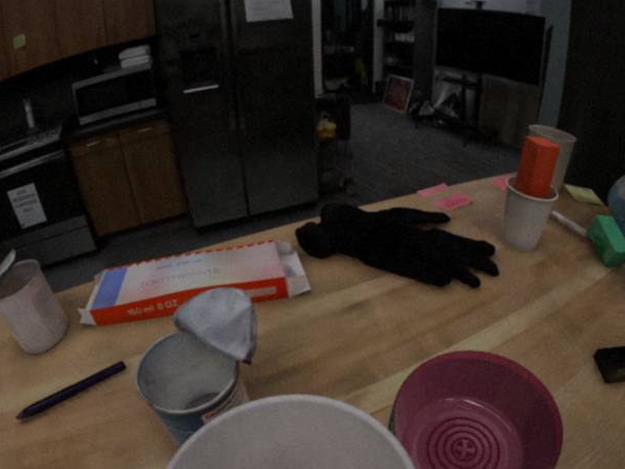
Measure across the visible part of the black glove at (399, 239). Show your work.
Physical size: about 24.3 cm
Endpoints: (320, 221), (494, 262)
Size in pixels = sqrt((494 - 320)^2 + (262 - 221)^2) = 179 px
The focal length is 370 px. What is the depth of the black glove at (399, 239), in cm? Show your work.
Depth = focal length * physical size / size in pixels = 370 * 24.3 / 179 = 50.2 cm
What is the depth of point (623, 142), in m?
0.710
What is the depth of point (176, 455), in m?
0.097
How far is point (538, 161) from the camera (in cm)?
42.0
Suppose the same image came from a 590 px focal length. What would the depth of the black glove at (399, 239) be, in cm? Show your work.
Depth = focal length * physical size / size in pixels = 590 * 24.3 / 179 = 80.1 cm
